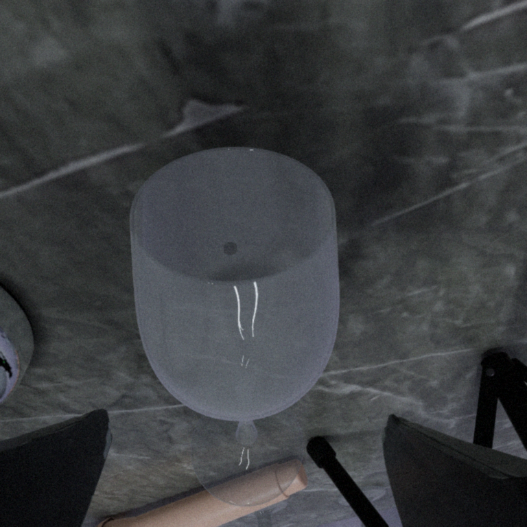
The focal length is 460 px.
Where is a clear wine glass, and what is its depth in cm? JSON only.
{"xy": [243, 335], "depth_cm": 13.0}
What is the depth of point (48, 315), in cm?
22.3
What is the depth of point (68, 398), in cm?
28.1
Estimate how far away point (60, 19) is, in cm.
13.1
